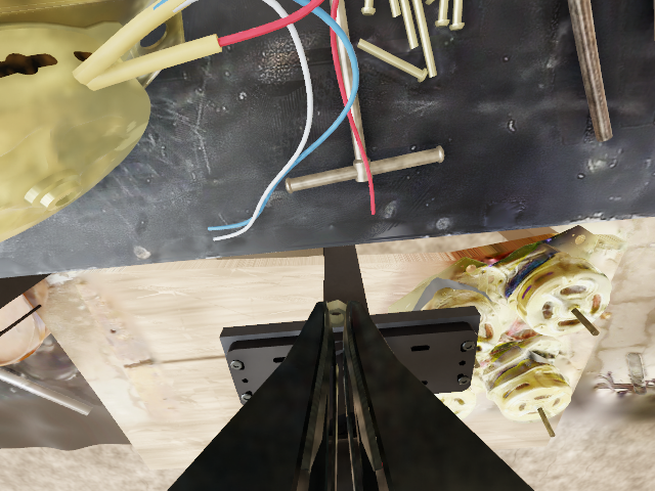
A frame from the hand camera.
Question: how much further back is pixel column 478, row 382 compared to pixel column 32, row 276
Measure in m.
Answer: 0.116 m

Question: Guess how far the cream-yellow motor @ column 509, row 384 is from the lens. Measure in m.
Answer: 0.527 m

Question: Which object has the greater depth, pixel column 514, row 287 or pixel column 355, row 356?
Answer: pixel column 514, row 287

